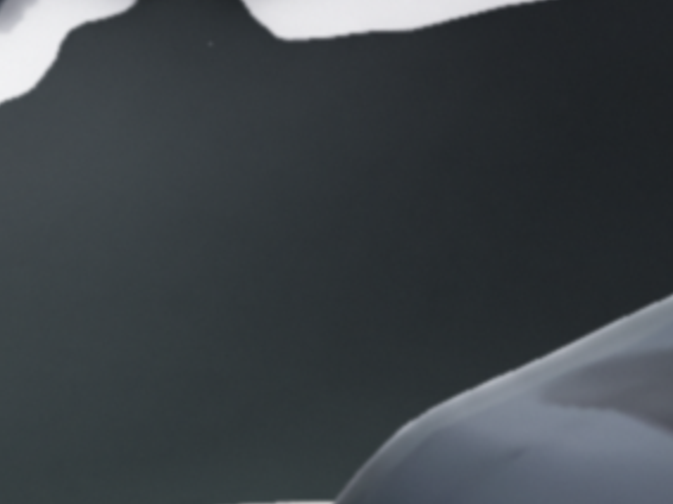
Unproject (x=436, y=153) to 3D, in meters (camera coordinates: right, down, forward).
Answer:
(0.015, -0.015, 0.605)

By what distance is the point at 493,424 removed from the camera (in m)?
0.298

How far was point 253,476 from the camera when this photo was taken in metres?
0.556

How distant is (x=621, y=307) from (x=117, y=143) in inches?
3.43

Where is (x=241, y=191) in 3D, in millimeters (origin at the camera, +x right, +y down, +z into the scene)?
(-14, -9, 600)

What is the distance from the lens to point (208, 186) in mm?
601

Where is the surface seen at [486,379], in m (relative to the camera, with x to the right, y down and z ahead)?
(0.022, 0.018, 0.568)

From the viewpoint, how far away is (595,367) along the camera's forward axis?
30.6cm

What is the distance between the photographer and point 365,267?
586mm

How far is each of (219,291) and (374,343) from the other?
0.085ft

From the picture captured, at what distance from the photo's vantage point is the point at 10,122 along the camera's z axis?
24.55 inches

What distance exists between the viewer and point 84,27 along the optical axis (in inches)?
25.20

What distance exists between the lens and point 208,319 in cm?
57.9

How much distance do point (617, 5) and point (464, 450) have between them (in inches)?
13.70

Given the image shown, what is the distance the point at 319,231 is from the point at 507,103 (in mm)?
42

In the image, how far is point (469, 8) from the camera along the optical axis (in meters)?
0.642
